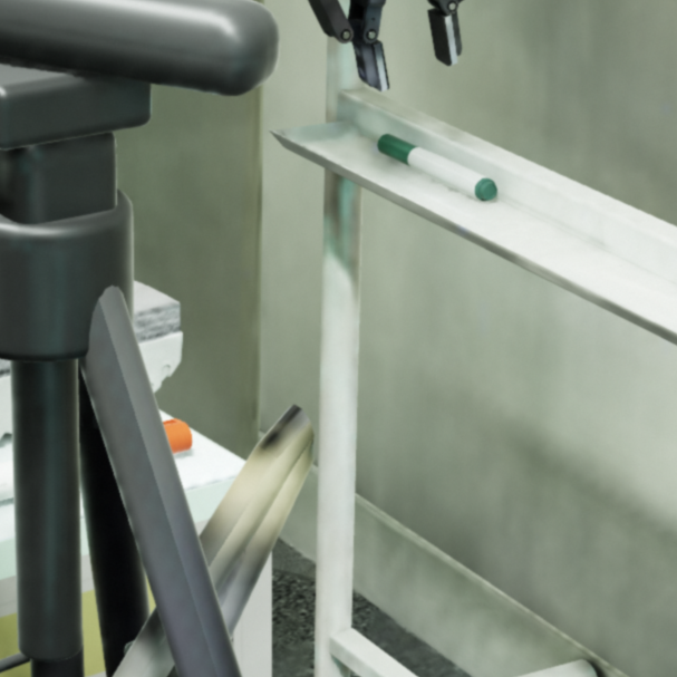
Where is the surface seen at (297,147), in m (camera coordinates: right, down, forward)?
(-0.031, -0.142, 1.964)

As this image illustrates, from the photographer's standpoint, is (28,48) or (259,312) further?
(259,312)

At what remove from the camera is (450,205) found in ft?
6.12

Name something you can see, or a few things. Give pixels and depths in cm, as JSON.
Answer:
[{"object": "green marker", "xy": [462, 179], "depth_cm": 188.3}]

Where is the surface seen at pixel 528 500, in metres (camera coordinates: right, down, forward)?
(0.177, 0.151, 2.458)

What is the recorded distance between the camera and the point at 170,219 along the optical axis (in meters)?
2.72

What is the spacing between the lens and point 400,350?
260.1 cm

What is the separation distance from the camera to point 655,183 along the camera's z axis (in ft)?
7.25

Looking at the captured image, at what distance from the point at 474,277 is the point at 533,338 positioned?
0.10m

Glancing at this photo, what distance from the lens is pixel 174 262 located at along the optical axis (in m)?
2.74

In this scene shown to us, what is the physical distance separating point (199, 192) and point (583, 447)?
1.876 ft

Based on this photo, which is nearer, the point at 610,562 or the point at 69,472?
the point at 69,472

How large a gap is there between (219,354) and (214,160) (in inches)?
8.57

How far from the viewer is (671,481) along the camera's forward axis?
2.26 meters

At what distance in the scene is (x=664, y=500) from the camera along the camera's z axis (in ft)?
7.47

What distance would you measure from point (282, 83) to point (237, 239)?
180mm

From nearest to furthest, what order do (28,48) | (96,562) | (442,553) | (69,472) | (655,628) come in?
(28,48) → (69,472) → (96,562) → (655,628) → (442,553)

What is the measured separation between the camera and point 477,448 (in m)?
2.52
